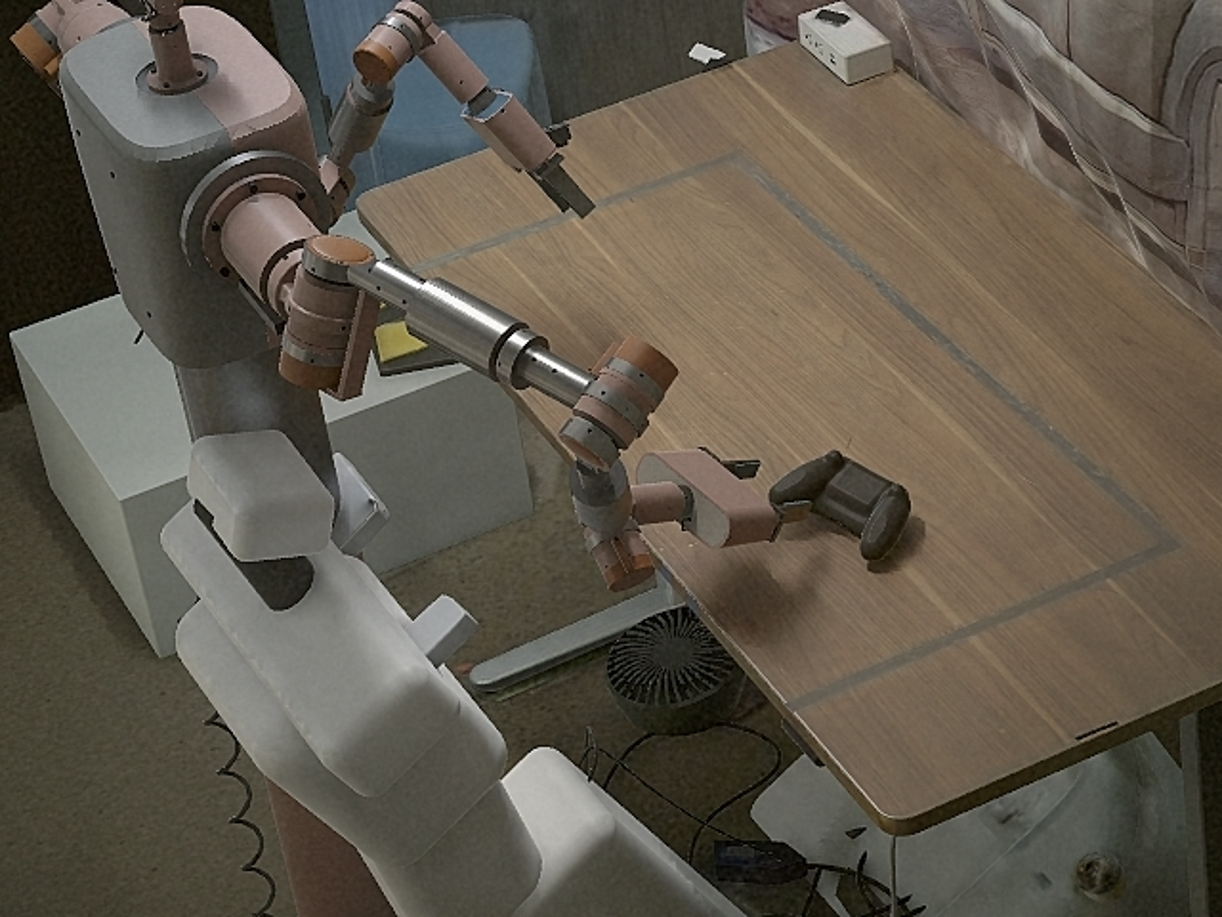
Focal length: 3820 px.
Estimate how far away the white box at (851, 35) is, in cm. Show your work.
True size ~ 8.5 cm
Edge pixels: (825, 66), (866, 19)
Size in pixels = sqrt((866 - 825)**2 + (66 - 19)**2) = 62 px
Depth = focal length * true size / size in pixels = 3820 * 8.5 / 62 = 523.7 cm
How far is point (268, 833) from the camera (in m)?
5.338
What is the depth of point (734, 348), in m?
4.630
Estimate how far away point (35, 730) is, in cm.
558.5
